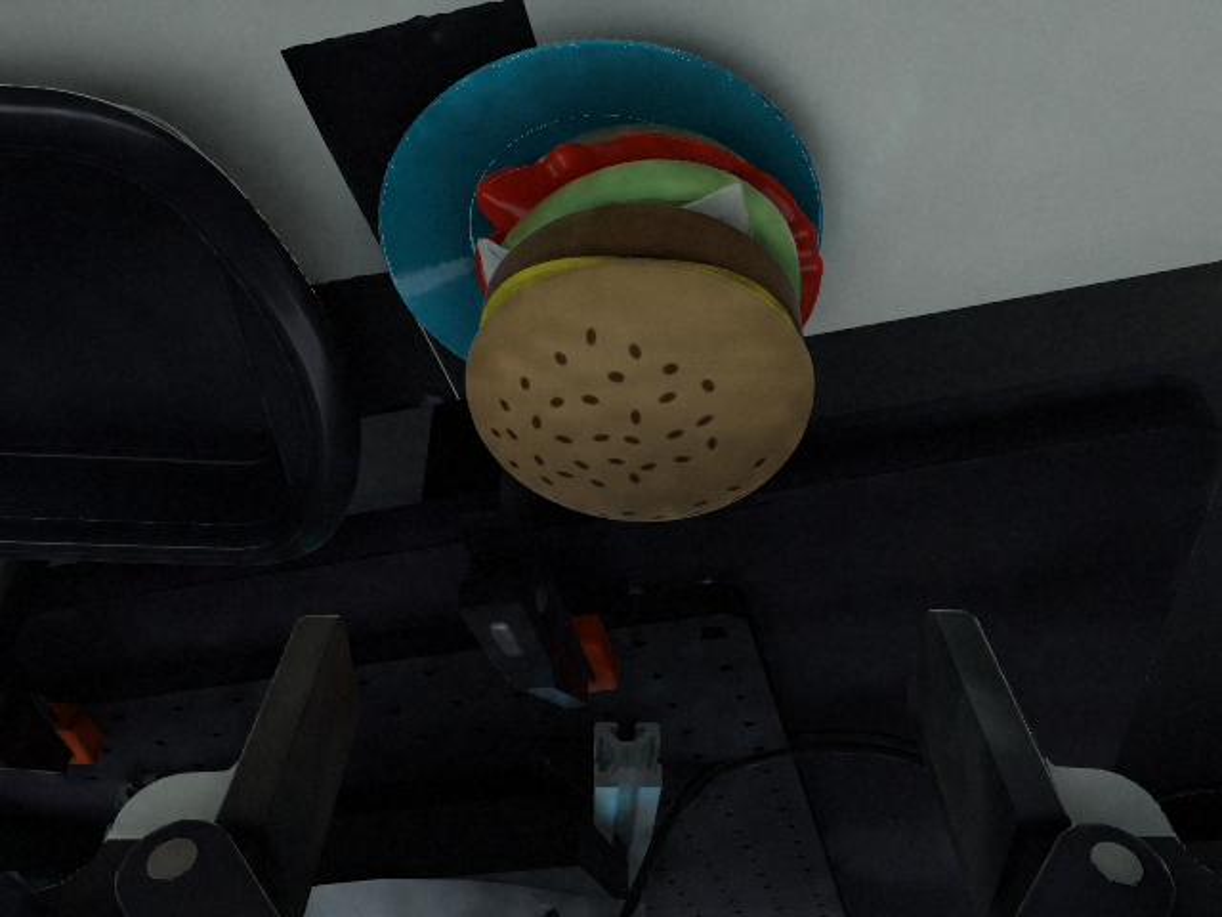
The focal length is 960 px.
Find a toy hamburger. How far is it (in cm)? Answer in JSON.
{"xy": [659, 232], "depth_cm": 17.3}
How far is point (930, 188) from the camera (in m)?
0.218
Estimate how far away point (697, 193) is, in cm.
18.1
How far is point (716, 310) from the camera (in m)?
0.168
